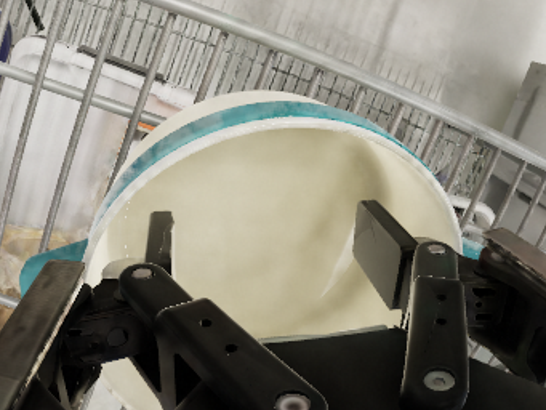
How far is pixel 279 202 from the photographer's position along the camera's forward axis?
0.197 m

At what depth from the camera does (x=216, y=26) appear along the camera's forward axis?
0.165 meters

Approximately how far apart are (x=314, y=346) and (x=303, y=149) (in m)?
0.105

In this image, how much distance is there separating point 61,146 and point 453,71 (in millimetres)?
801

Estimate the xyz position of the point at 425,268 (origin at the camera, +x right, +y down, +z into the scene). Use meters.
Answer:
(0.038, 0.016, 0.121)

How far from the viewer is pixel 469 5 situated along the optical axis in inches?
36.88

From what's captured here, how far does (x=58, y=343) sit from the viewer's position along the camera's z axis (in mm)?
95

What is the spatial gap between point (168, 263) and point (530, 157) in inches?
7.10

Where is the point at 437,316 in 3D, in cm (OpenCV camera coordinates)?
(3.4, 2.3, 9.7)

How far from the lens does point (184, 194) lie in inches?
7.41

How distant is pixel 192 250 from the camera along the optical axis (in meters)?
0.199

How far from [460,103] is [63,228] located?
0.837 meters

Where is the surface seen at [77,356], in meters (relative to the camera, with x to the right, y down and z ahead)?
(-0.045, 0.038, 0.109)

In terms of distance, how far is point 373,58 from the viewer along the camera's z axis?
93.8cm

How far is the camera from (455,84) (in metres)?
0.999

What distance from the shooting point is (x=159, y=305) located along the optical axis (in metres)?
0.104

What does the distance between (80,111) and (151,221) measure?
0.184 feet

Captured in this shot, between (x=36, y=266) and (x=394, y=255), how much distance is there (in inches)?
4.16
